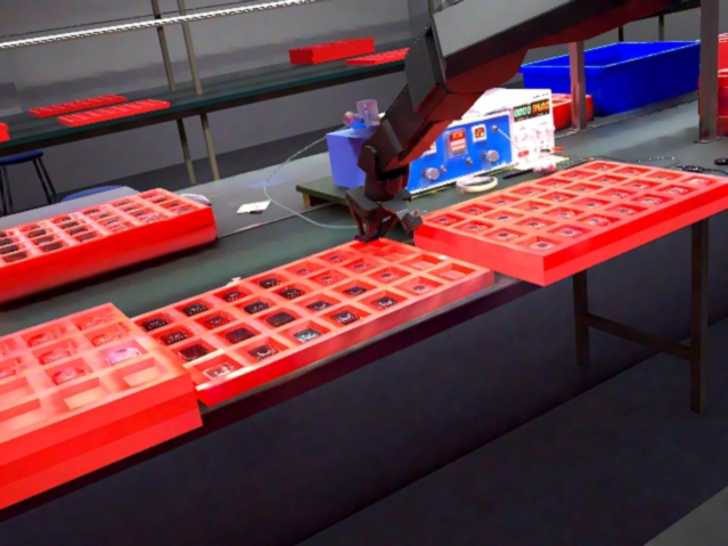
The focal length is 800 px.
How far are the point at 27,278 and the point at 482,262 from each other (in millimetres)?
848

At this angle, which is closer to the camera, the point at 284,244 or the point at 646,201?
the point at 646,201

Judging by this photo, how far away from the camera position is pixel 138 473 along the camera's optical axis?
7.486 ft

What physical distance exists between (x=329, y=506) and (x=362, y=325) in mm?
1040

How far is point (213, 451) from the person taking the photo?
2337mm

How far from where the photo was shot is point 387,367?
8.839 feet

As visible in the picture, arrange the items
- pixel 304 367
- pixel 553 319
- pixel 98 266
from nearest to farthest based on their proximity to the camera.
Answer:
pixel 304 367
pixel 98 266
pixel 553 319

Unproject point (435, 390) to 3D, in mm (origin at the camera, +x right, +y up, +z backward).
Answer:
(225, -368, -2504)

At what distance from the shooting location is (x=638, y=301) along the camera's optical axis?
9.587 feet

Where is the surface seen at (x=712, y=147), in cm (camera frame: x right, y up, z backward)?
(82.0, 29.5, -187.7)

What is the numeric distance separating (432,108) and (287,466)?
1377mm

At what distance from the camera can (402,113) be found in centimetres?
119.7

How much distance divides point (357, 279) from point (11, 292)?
0.679 metres

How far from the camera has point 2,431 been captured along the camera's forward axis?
86.0 centimetres

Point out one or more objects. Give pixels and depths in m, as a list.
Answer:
- red foam tray (515, 253): 1.255 m

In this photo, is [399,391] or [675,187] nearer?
[675,187]

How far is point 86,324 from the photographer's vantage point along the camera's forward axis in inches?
44.73

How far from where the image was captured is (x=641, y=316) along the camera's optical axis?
280.3 cm
